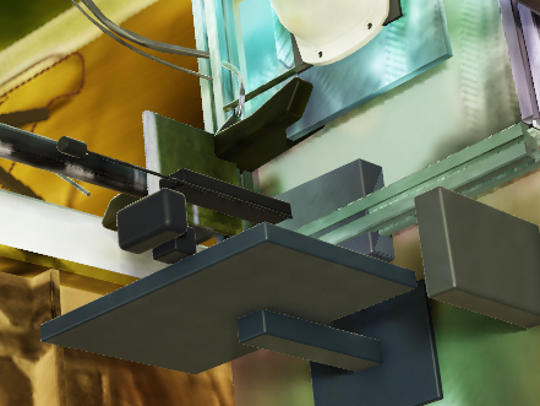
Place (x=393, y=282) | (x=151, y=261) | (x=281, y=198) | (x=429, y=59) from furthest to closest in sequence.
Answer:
(x=151, y=261), (x=281, y=198), (x=429, y=59), (x=393, y=282)

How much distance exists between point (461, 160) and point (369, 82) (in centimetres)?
18.0

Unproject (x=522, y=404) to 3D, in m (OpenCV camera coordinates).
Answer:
(0.263, 0.210, 1.559)

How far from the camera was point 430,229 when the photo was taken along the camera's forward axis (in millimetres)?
1470

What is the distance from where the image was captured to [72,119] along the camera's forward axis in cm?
231.7

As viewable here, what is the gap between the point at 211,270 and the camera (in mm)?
1457

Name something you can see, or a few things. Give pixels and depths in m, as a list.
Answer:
- black angular block (279, 113): 1.803 m
- dark square box (489, 280): 1.481 m
- dark rectangular slab (227, 288): 1.507 m

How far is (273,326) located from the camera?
156.9cm

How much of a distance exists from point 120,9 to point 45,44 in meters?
0.208

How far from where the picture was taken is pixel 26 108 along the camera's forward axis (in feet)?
7.381

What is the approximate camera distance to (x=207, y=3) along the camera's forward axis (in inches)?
78.48

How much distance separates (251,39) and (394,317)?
0.482 metres

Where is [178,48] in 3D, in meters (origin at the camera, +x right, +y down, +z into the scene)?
(-0.107, -0.179, 1.748)

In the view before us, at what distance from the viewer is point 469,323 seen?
1.631 metres

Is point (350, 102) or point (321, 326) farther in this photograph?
point (350, 102)

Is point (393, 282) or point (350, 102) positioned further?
point (350, 102)

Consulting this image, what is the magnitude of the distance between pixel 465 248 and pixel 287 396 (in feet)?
1.350

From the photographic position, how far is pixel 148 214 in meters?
1.448
